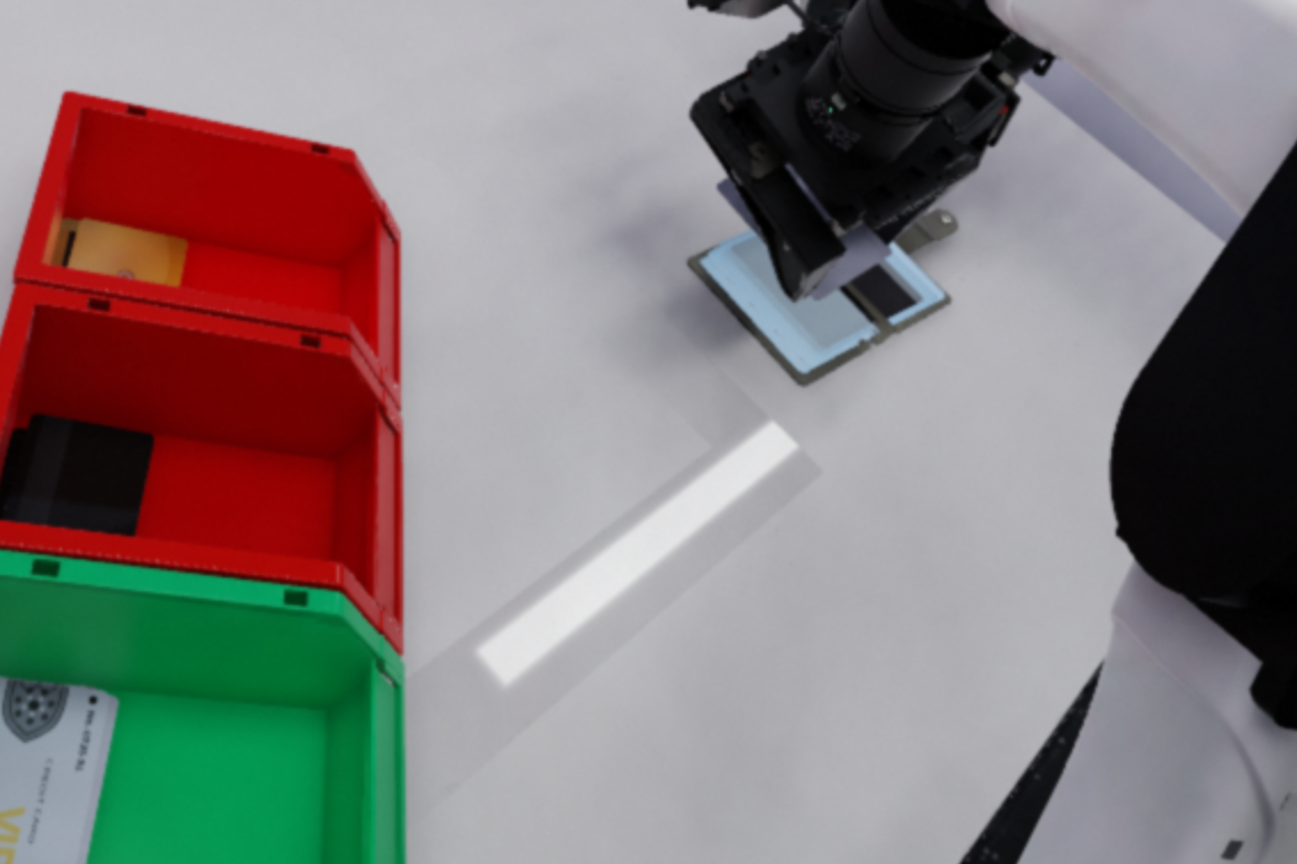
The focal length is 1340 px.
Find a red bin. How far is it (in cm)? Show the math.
Pixel: (283, 264)
Edge pixels: (41, 169), (400, 288)
Apparent size = √((400 - 41)² + (288 - 169)²) = 378 px
Actual size ≈ 18.3 cm
Depth = focal length × actual size / apparent size = 1340 × 18.3 / 378 = 64.9 cm
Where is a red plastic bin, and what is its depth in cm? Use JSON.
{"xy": [280, 445], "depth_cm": 62.0}
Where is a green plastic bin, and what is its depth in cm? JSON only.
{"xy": [299, 723], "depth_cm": 54.1}
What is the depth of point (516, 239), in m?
0.78
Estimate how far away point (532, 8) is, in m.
0.95
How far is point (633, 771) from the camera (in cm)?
58.0
